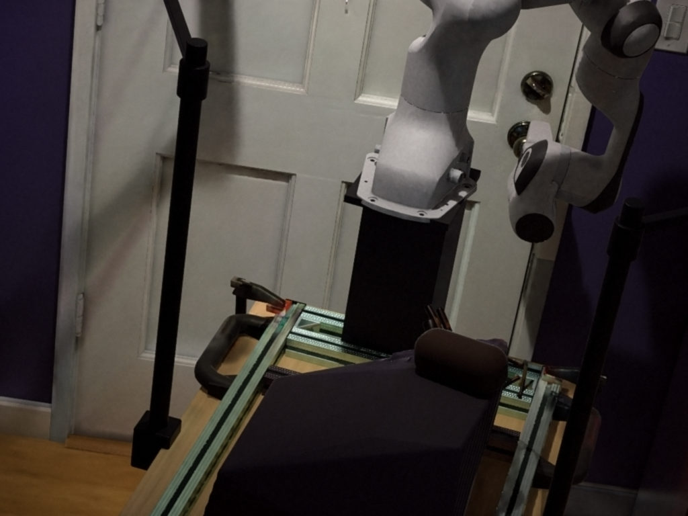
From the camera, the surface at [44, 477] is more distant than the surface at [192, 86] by 1.37 m.
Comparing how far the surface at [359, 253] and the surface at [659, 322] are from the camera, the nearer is the surface at [359, 253].
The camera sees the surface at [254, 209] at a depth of 3.45 m.
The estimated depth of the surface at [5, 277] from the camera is 3.55 m.
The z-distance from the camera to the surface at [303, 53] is 3.26 m.
